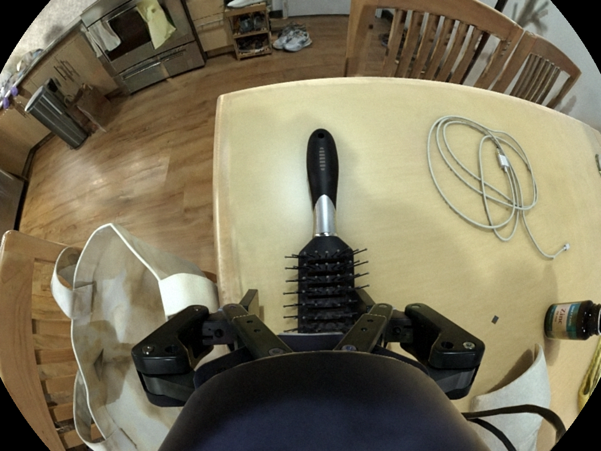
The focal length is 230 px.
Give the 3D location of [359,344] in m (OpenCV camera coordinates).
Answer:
(0.021, 0.043, 0.075)

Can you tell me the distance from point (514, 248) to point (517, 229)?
27 mm

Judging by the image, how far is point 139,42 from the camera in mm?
983

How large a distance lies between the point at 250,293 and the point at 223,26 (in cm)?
183.9

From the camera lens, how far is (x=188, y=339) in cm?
9.3

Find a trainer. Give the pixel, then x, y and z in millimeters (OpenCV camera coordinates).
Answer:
(298, 45), at (-15, -1327, 1353)

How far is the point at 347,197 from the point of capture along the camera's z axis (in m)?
0.210

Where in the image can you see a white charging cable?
(504,165)

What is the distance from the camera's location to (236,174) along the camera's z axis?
0.221 metres

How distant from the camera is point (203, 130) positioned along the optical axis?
1.182m

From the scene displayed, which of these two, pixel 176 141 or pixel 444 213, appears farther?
pixel 176 141

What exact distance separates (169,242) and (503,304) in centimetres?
118.9

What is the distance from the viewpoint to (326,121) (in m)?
0.236

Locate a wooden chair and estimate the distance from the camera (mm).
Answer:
(364, 21), 297 mm

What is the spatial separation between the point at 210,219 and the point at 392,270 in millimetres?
973

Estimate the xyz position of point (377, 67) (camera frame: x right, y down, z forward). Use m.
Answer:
(0.545, -1.118, 1.312)

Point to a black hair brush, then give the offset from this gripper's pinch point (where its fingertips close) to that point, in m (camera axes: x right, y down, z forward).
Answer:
[323,202], offset (0.014, -0.075, 0.016)

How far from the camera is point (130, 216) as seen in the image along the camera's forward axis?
41.33 inches

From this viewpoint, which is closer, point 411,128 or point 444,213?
point 444,213

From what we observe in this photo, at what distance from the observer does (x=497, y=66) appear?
0.351 m
